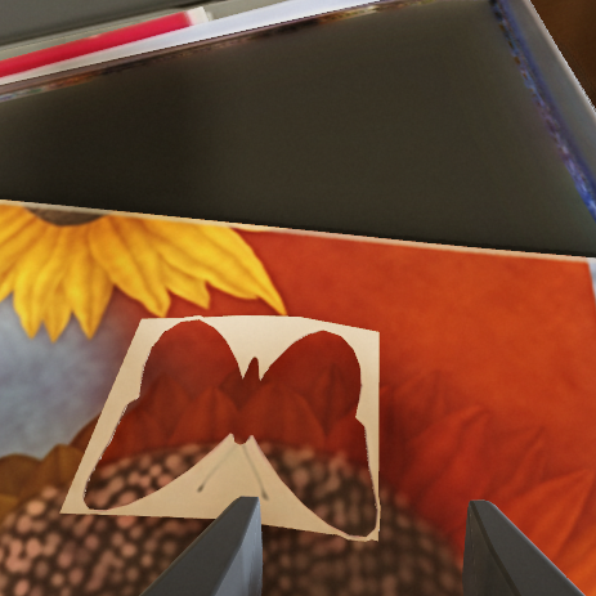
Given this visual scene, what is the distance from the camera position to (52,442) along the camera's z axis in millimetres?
173

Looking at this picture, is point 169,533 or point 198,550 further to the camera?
point 169,533

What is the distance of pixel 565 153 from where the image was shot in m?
0.220

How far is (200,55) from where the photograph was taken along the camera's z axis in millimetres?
244

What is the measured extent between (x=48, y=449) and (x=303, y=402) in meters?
0.052

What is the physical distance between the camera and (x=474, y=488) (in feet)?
0.536

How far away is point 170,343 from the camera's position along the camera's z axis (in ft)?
0.598

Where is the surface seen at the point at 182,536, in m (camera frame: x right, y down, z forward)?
(-0.022, 0.045, 0.162)

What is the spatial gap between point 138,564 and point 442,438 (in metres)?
0.063

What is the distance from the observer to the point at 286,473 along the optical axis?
0.548 ft

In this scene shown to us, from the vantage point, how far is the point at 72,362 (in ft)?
0.595

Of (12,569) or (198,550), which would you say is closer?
(198,550)

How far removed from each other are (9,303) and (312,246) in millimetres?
68

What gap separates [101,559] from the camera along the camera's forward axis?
161 mm

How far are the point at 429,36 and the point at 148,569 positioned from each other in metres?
0.167

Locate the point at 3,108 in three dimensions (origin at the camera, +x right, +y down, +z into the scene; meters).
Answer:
(-0.083, -0.053, 0.238)

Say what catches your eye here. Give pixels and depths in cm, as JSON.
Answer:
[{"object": "cream paper offcut", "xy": [198, 500], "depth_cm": 16.3}]
